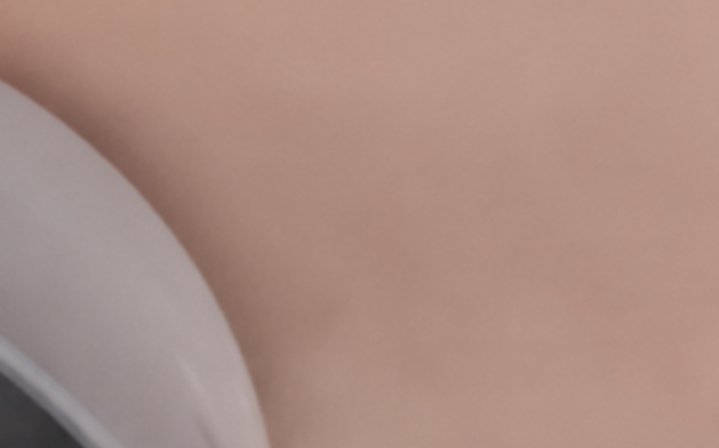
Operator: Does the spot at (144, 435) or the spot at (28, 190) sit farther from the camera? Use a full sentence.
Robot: In this photo, of the spot at (144, 435) and the spot at (28, 190), the more distant one is the spot at (28, 190).
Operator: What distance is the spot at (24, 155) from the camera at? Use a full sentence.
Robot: Along the camera's viewing axis, the spot at (24, 155) is 17.5 cm out.
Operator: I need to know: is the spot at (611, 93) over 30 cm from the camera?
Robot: no
